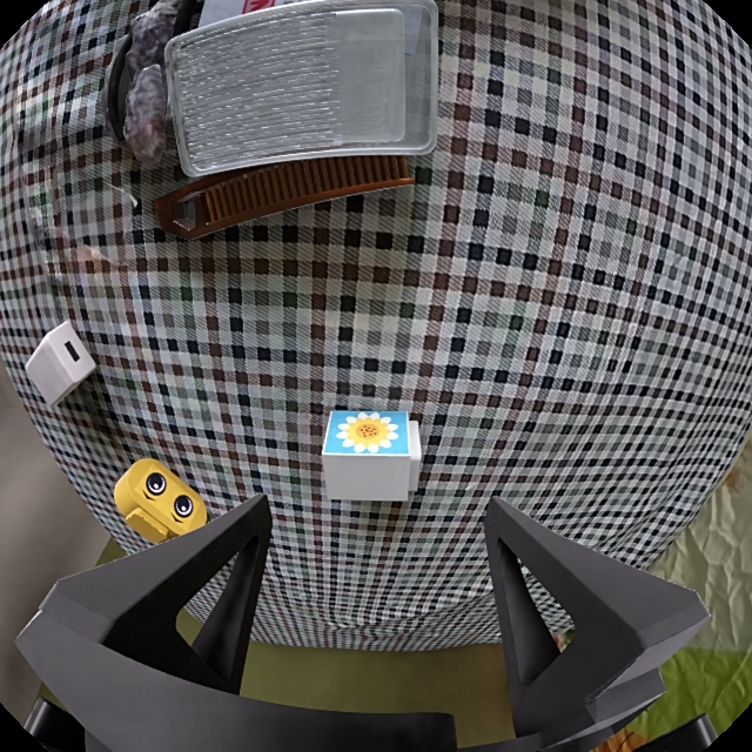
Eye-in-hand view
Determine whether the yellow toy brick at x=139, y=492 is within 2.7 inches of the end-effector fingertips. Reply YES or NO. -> NO
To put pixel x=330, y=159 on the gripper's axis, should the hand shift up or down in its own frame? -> up
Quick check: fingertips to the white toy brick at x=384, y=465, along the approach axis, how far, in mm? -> about 38 millimeters
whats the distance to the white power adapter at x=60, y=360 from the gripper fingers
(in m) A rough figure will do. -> about 0.19 meters
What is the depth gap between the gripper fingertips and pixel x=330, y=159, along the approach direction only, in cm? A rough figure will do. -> about 4 centimeters
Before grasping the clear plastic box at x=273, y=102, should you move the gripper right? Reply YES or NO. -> NO
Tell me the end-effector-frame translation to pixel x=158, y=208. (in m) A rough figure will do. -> 0.09 meters to the left, then 0.11 meters up, then 0.04 meters forward
